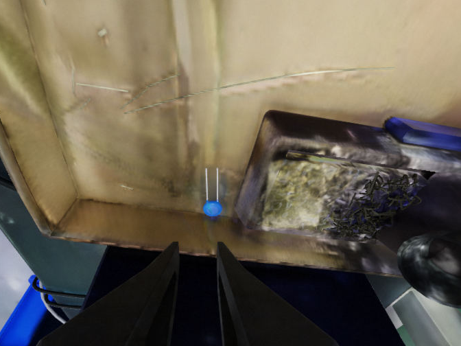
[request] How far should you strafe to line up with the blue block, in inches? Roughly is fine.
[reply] Right by 4 inches.
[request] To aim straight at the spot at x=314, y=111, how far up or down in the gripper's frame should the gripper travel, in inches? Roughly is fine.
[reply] Up by 3 inches.
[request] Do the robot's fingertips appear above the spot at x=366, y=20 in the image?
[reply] No.
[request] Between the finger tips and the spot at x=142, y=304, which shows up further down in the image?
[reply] In the image, the spot at x=142, y=304 appears further down.
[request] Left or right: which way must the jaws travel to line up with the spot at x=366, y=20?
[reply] Right.
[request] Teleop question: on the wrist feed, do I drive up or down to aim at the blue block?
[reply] Up.
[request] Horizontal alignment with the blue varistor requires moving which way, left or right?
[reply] Right.
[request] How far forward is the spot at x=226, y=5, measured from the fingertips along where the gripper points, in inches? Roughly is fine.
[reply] 1 inch.
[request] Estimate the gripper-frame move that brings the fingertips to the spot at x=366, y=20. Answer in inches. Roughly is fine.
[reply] Right by 3 inches / up by 4 inches / forward by 1 inch.
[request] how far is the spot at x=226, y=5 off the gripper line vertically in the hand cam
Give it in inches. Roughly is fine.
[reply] Up by 4 inches.
